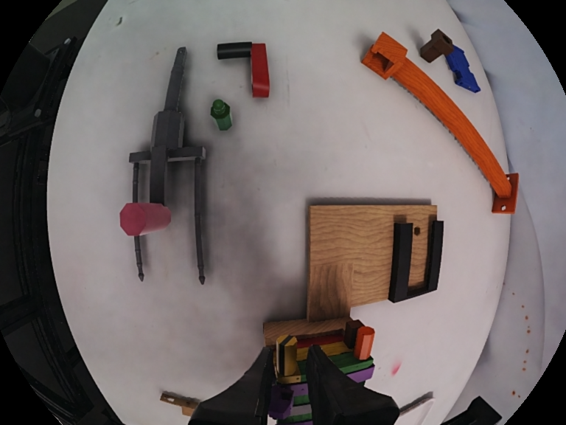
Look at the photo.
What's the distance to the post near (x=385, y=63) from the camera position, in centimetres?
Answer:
17.2 centimetres
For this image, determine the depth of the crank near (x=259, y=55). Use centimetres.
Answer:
14.4 centimetres
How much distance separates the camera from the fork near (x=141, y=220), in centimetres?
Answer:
9.5 centimetres
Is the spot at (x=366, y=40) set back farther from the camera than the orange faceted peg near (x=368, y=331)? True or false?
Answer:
true
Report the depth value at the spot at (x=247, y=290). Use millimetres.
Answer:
165 millimetres
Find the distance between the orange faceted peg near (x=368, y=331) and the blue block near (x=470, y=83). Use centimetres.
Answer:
37.2 centimetres
